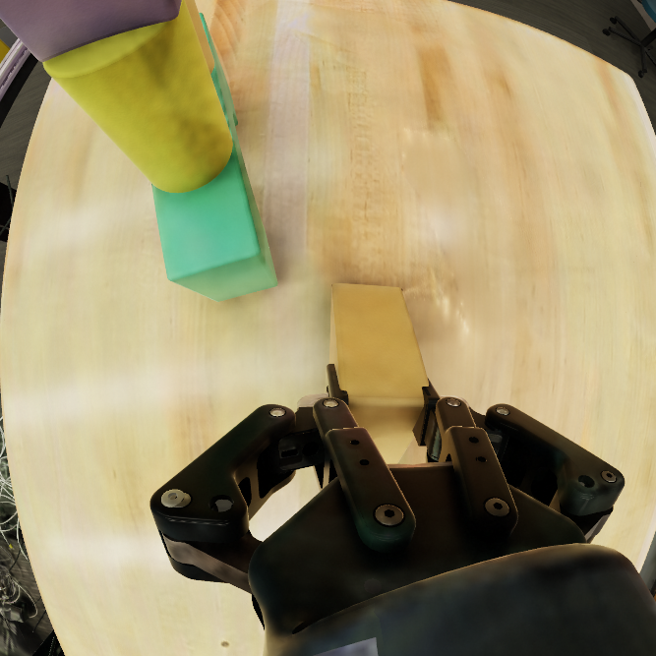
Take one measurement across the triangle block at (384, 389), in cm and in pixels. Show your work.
Physical size ~ 8.8 cm
Edges: (354, 284), (403, 455)
Size in the image = sqrt((403 - 354)**2 + (455 - 284)**2) = 178 px
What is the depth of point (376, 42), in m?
0.186
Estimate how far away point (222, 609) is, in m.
0.213
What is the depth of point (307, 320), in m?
0.200
